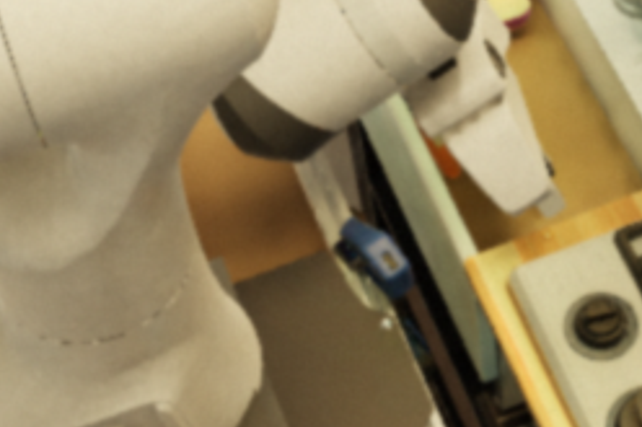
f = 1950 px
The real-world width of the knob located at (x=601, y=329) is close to 0.1ft.
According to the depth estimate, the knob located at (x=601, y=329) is 4.2ft from the camera.
